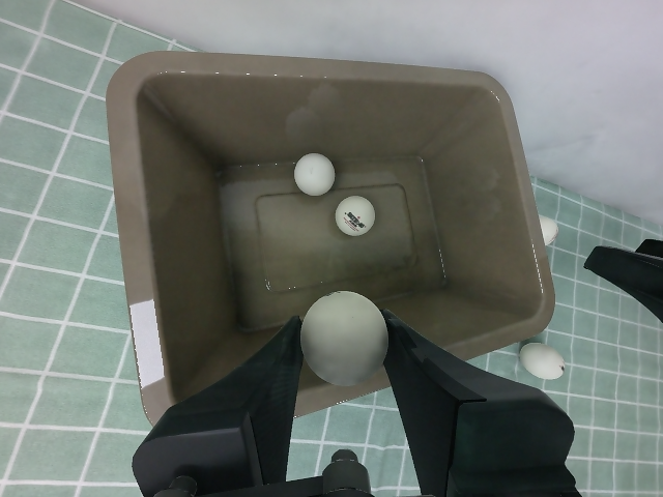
<question>Would point x=325, y=122 be farther from the viewpoint than the white table tennis ball @ x=334, y=352? Write 1 for yes and 0 for no.</question>
<answer>1</answer>
<question>How far is point x=416, y=80 from where the picture was taken? No need to be exact. Write numbers in words.</question>
<answer>seven inches</answer>
<question>Please identify which of point x=39, y=209 and point x=348, y=366 is nearest the camera.</question>
<answer>point x=348, y=366</answer>
<question>Estimate the camera's range to point x=260, y=176. No need to be exact. Write numbers in words.</question>
<answer>nine inches</answer>
<question>Looking at this photo, what's the depth of point x=67, y=426? No need to be exact. Write numbers in words.</question>
<answer>seven inches</answer>
